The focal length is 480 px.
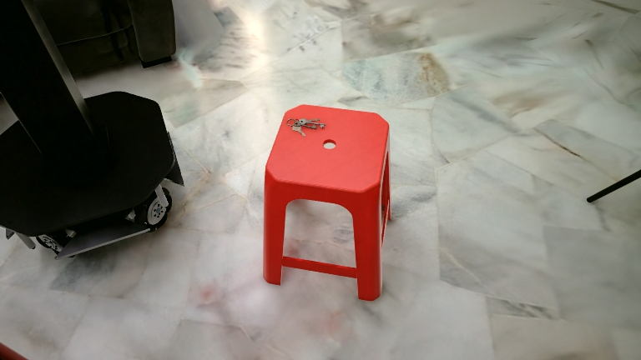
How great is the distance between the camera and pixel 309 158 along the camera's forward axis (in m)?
1.153

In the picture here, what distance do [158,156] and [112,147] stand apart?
15.4 centimetres

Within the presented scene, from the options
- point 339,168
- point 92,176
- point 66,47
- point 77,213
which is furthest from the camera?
point 66,47

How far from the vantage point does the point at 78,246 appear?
135.6 centimetres

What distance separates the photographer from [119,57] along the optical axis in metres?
2.067

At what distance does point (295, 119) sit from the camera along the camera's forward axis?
1244mm

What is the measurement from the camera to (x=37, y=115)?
121.1cm

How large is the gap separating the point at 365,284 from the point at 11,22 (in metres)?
1.060

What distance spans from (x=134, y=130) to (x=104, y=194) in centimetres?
25.6

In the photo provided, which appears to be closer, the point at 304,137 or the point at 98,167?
the point at 304,137

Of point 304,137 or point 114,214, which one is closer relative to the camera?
point 304,137

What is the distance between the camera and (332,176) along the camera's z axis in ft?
3.660

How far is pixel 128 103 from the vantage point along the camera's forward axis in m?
1.569

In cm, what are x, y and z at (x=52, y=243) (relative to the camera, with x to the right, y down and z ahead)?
(-79.8, 19.0, 141.9)

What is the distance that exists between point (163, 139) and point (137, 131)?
0.097m

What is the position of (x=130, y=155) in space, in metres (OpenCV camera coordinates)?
(-0.564, -0.073, 1.417)

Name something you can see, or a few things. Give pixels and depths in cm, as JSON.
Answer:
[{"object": "red plastic stool", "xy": [359, 165], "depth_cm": 113.6}, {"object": "keys", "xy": [294, 128], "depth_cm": 121.8}]

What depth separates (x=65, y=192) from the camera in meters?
1.328
